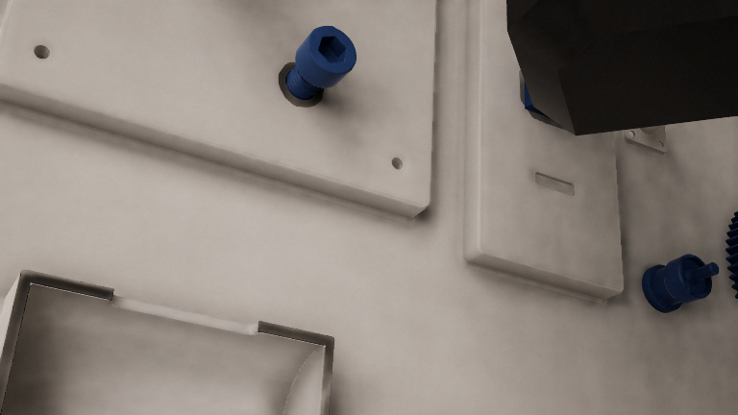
(1) What's the distance to the point at (552, 390) from the camera position, in millimeters? Number only.
Solution: 252
(2) Under 100 mm from the camera, the small blue fastener seen at (324, 69)? Write 1 for yes and 0 for no.
Solution: 0
(3) What depth would a depth sensor at the camera report for the small blue cylinder seen at (681, 280), in millimeters? Number only.
Solution: 270
(4) How far is the point at (213, 146) from where the picture was taken, in millimeters? Number only.
Solution: 219
(5) Where along the depth axis is the point at (417, 315), counting from the camera, in millimeters? Number only.
Solution: 240
(6) What's the depth to the point at (452, 42), in millimeters? Number only.
Solution: 281
(7) Judging from the image, how far is the small blue cylinder seen at (681, 280) from the small blue fastener seen at (324, 69), in millimeters? Number only.
Solution: 125
